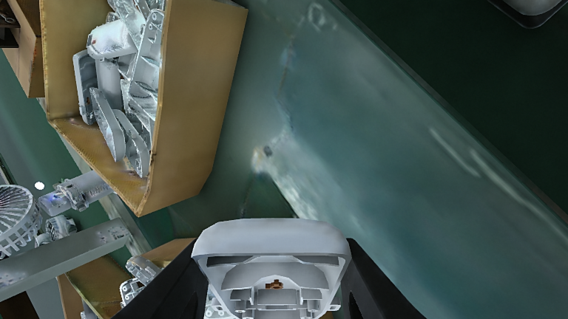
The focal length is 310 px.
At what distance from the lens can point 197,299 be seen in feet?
0.278

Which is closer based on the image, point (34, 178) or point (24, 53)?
point (24, 53)

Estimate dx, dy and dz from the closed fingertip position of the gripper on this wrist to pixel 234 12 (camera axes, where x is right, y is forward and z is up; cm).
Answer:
(-3.5, 14.2, 14.4)

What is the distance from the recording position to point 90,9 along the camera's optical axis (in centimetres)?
33.3

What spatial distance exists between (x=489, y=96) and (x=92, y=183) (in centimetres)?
87.9

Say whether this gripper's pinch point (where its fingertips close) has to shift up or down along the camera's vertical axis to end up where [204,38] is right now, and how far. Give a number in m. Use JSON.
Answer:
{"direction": "up", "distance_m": 0.120}

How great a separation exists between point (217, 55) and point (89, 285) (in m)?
0.427

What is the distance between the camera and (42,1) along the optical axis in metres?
0.298

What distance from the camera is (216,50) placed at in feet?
0.797

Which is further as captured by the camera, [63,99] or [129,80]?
[63,99]

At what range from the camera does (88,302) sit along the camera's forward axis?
44.2 cm

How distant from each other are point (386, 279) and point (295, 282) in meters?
0.049

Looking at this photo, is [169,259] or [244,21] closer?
[244,21]

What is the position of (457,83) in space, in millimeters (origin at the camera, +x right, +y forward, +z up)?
(459, 810, 203)

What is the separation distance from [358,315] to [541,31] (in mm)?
897

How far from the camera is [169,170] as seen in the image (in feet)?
0.888

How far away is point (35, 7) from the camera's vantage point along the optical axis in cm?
39.8

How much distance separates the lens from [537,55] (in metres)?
0.707

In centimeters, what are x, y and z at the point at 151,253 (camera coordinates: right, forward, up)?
(-14.8, 34.2, -10.6)

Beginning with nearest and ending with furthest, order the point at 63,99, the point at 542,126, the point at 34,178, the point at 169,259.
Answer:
the point at 169,259
the point at 63,99
the point at 34,178
the point at 542,126

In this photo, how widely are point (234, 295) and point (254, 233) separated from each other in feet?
0.196

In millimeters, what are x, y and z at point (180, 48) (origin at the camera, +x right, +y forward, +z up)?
(-74, 217, 79)

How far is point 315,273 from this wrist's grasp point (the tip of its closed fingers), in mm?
25

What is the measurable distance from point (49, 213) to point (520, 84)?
0.957 m

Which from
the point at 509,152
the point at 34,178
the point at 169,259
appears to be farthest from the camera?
the point at 509,152

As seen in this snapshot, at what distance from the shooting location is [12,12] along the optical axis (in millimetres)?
399

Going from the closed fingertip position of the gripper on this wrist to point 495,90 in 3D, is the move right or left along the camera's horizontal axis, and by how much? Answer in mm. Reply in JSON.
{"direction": "right", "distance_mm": 534}
